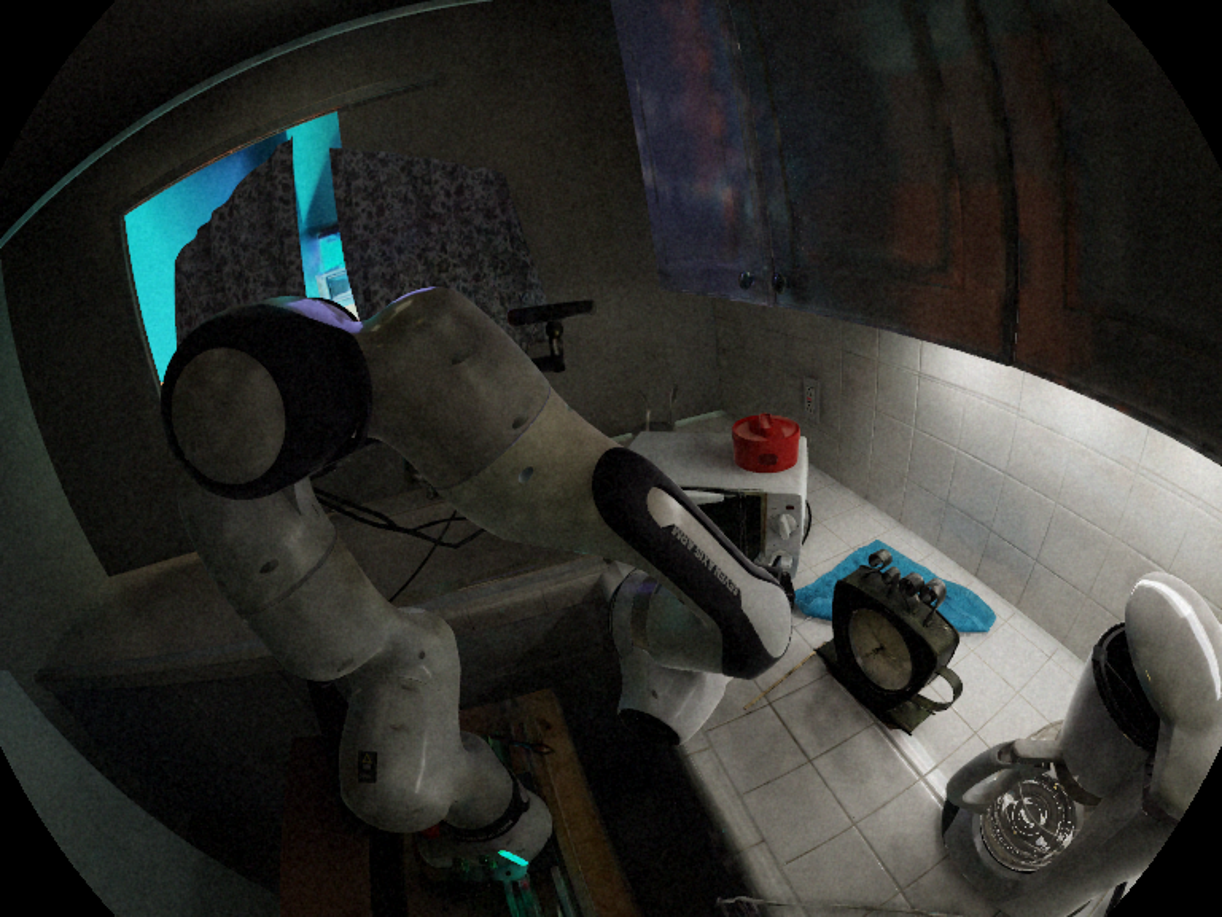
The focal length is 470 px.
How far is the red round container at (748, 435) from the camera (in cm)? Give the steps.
Physical span: about 11.2 cm
Edge pixels: (733, 442), (798, 442)
Span in pixels = 798 - 733 = 65 px
Distance from the camera = focal length * physical span / span in pixels = 470 * 11.2 / 65 = 81.0 cm
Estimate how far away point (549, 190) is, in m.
1.162
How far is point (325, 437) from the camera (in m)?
0.201
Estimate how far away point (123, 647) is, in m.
0.734
